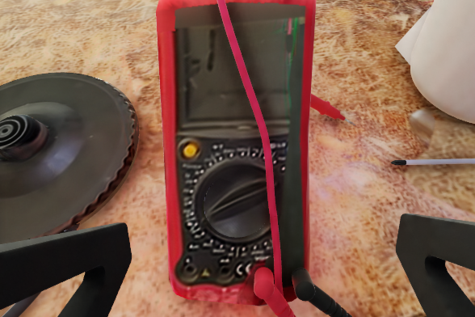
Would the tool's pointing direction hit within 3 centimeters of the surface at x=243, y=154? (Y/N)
Y
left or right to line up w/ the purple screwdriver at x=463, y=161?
right
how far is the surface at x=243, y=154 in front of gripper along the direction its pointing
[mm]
51
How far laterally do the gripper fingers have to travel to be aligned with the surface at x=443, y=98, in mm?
153 to the right
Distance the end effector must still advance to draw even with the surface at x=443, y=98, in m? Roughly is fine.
0.15
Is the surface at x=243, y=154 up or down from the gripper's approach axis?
up
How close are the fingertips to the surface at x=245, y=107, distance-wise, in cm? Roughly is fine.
7
